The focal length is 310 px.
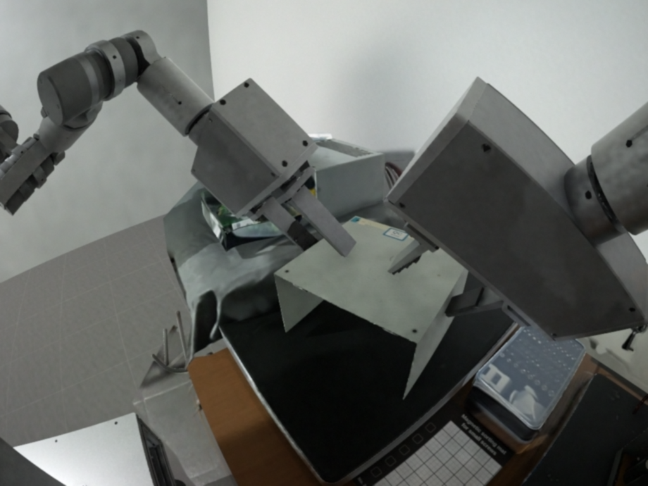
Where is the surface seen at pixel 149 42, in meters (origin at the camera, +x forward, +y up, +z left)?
(0.234, 0.201, 0.176)

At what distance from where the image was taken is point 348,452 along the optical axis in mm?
239

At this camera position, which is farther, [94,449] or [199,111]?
[94,449]

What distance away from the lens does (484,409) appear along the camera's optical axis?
10.57 inches

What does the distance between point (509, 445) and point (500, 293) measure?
0.21m

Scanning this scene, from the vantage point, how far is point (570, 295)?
137 mm

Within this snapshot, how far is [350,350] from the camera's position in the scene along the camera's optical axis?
0.34 metres

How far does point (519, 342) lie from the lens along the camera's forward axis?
31.7 centimetres

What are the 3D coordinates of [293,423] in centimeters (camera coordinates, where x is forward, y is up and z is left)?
(26.8, -17.5, 2.9)

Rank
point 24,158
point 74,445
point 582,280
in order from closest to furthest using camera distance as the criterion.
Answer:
point 582,280 → point 24,158 → point 74,445

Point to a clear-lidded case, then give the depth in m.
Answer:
[478, 407], 0.275 m

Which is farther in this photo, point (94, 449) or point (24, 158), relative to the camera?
point (94, 449)

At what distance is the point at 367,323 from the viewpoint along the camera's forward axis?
0.38 meters

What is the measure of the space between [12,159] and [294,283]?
506mm

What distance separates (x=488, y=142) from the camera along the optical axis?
109 mm

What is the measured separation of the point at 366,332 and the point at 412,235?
0.20 m

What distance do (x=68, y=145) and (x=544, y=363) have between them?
68.6 centimetres

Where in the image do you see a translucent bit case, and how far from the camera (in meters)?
(523, 368), 0.283 meters

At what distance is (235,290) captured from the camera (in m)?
0.38
